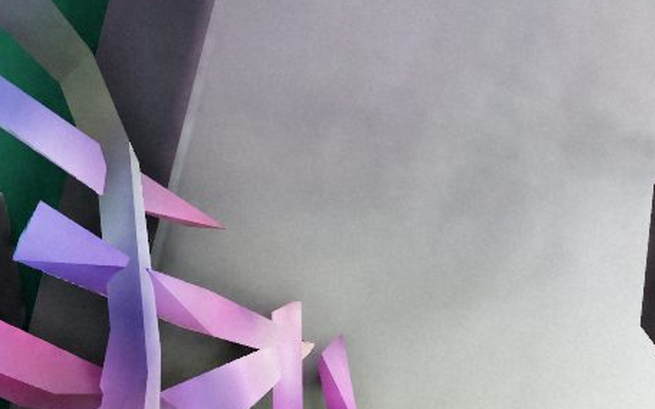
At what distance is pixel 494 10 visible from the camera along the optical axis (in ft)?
0.209

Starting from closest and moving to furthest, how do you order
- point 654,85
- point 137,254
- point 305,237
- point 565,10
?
point 137,254 → point 305,237 → point 565,10 → point 654,85

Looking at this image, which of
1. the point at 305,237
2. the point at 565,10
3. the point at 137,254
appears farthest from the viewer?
the point at 565,10

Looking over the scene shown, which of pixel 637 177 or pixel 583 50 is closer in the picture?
pixel 583 50

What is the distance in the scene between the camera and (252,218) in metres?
0.047

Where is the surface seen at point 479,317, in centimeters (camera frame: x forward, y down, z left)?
(7.5, 1.0, -1.4)

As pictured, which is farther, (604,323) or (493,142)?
(604,323)

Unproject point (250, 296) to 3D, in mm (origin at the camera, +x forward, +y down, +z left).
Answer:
(49, 6, 5)

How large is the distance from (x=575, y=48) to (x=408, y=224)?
0.093 feet

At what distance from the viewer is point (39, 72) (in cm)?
9.9

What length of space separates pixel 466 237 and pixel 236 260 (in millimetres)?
28

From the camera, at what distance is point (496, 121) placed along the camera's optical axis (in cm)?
6.8

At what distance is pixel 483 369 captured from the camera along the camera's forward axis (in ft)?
0.257

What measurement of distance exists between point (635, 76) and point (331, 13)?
5.5cm

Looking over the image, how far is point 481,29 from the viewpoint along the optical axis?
6.3 cm

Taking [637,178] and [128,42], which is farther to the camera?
[637,178]

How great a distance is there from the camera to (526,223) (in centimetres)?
7.8

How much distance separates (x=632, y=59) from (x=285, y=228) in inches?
2.21

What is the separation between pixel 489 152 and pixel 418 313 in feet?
0.049

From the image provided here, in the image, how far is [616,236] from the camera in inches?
3.93

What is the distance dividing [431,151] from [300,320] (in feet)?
0.059

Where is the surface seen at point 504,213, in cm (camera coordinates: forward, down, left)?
(7.4, 0.1, -1.6)

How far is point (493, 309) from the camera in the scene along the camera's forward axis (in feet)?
0.252
